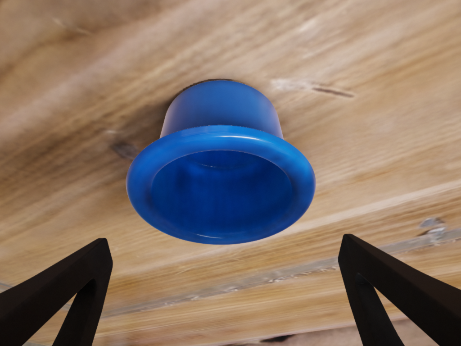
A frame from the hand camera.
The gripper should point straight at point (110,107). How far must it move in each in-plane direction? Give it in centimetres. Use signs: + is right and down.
(-5.6, -4.0)

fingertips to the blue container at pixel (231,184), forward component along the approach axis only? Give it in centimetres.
5.5

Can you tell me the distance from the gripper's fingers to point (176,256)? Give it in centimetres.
17.0

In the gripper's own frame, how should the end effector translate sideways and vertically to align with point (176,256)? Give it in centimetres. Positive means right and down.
(-4.5, 11.6)

